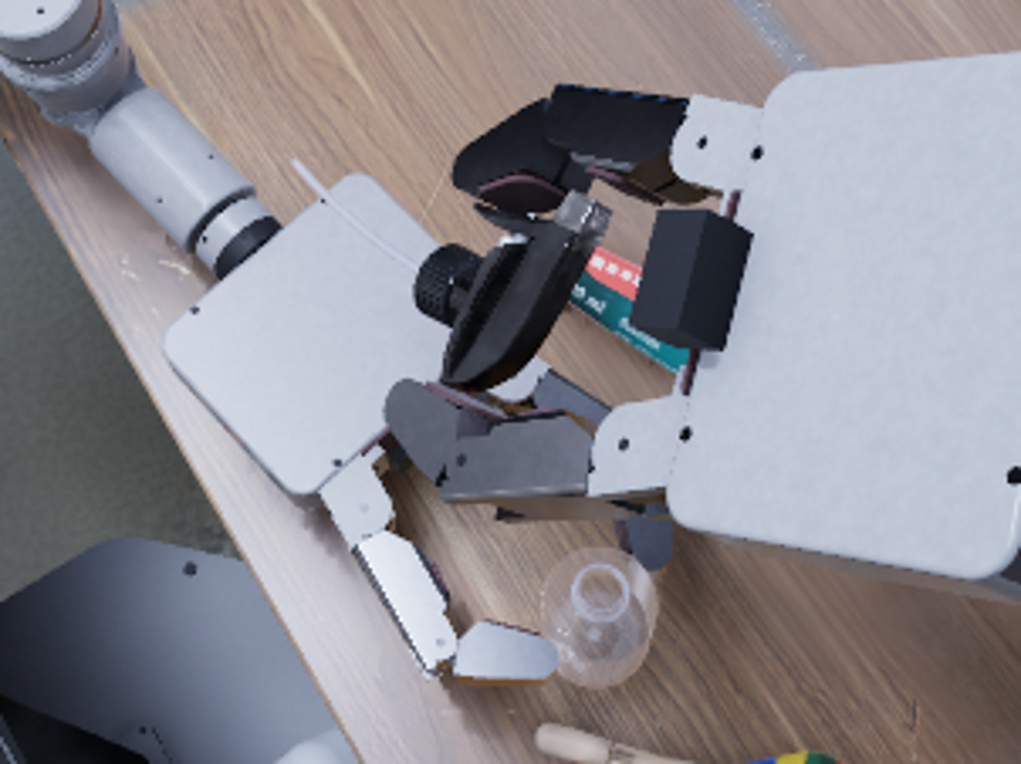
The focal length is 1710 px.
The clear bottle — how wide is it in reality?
Approximately 0.057 meters.

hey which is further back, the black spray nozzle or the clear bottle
The clear bottle is more distant.

